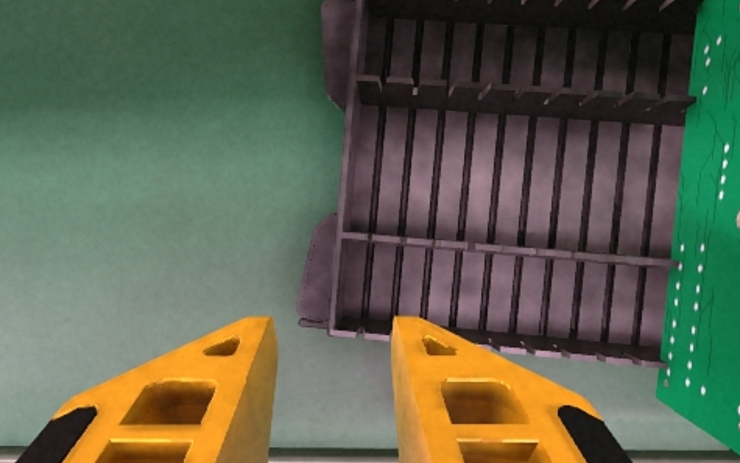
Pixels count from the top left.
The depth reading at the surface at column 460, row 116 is 221 millimetres.
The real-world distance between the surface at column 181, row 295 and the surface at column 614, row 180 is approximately 200 millimetres.
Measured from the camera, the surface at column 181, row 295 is 232 millimetres away.
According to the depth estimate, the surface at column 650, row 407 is 224 millimetres from the camera.
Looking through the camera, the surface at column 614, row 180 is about 219 millimetres away.
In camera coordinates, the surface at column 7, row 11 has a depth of 238 millimetres.
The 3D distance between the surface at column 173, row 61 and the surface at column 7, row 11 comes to 86 millimetres.
